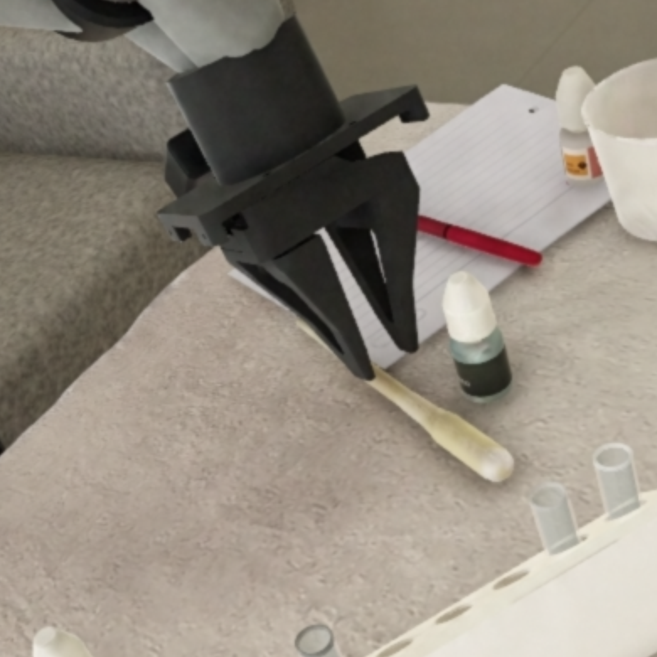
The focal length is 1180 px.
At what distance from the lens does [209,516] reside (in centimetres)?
49.7

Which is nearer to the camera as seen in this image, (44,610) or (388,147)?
(44,610)

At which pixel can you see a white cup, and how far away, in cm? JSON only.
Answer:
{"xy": [644, 154], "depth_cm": 52.0}

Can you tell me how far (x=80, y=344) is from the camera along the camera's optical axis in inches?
55.89

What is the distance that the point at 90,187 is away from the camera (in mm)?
1570

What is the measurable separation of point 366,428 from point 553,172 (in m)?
0.19

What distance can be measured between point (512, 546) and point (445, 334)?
0.13m

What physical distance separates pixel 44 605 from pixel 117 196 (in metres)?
1.10

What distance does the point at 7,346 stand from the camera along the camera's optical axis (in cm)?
134.5

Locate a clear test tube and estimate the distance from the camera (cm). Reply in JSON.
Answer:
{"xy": [546, 511], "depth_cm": 35.9}

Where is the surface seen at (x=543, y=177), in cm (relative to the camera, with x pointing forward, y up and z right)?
(61.7, 7.6, 10.8)

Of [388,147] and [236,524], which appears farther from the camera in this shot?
[388,147]

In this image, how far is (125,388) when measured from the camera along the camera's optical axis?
1.920 ft

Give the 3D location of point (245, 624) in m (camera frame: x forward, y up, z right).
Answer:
(0.446, -0.113, -0.032)

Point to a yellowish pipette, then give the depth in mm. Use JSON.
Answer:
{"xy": [465, 435], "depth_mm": 472}

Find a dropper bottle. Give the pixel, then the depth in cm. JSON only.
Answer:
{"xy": [487, 378], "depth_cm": 49.4}

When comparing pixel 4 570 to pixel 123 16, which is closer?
pixel 123 16

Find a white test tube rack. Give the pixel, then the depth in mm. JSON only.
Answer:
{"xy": [602, 619], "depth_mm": 369}

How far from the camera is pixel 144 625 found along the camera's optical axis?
18.07 inches

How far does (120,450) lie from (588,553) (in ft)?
0.86

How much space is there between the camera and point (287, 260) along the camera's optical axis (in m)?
0.45

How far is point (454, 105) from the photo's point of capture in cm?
71.1
